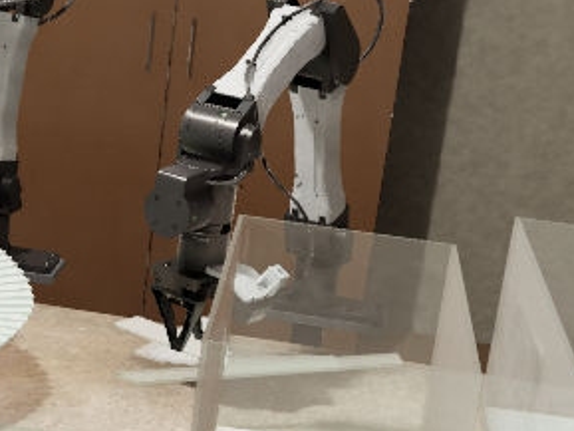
For this image, determine the depth of pixel (201, 64). In m, please. Tell me briefly.
=> The depth of pixel (201, 64) is 3.60 meters.
Work out how far pixel (219, 36) is from the camera's viewpoint. In m, please. Use a full sentence.
=> As far as I can tell, pixel (219, 36) is 3.58 meters from the camera.
Does pixel (211, 58) lie farther from the camera than pixel (296, 68)?
=> Yes.
How far do you reckon pixel (211, 58) is from pixel (4, 62) in m? Tell me briefly.
=> The straight-line distance between pixel (211, 58) and pixel (4, 62) is 1.64 meters.
How far is pixel (4, 62) from me, looking through this camera in m? Use a full sentence.
=> Relative to the camera, pixel (4, 62) sits at a depth of 1.98 meters.
